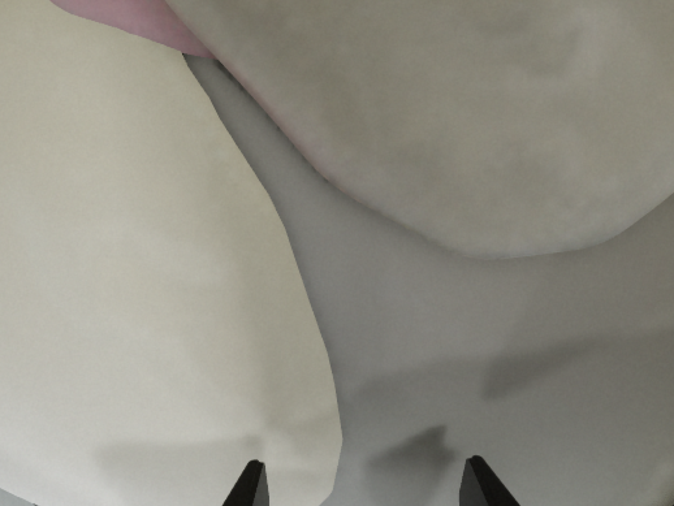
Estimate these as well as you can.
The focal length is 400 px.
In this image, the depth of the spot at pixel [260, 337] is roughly three inches.
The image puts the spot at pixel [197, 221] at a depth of two inches.
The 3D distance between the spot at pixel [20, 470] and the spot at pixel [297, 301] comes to five inches.
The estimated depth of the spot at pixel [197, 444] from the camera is three inches.
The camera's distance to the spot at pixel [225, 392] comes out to three inches.
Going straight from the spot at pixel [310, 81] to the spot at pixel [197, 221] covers one inch.
